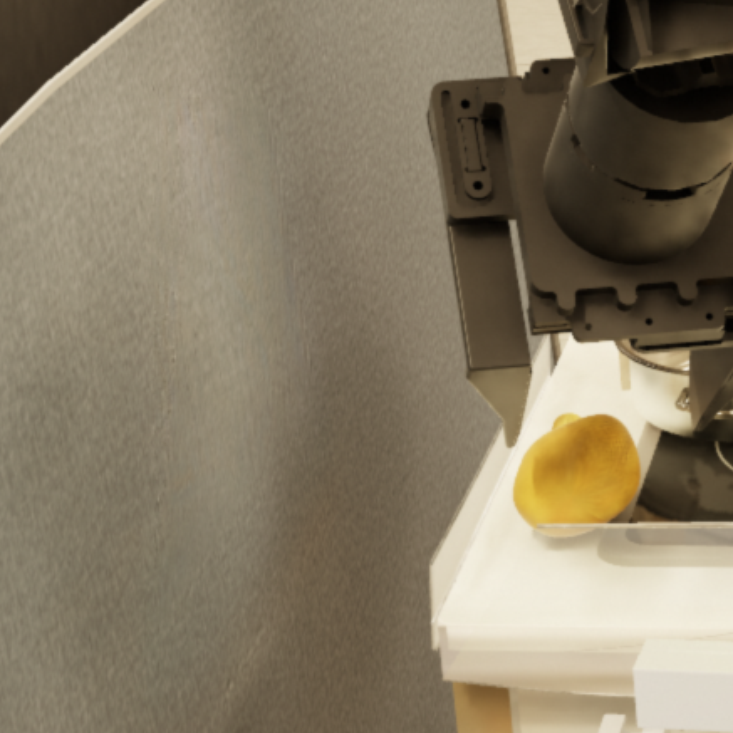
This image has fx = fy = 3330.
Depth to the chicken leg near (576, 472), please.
The chicken leg near (576, 472) sits about 1.16 m away.
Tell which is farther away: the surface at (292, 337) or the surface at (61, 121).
The surface at (292, 337) is the more distant one.
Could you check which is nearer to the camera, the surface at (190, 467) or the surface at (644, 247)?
Pretty sure it's the surface at (644, 247).
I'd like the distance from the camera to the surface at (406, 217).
About 1.72 m from the camera.
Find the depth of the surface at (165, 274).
Looks like 1.35 m.
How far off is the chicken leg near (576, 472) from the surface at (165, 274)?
Roughly 0.26 m in a straight line.
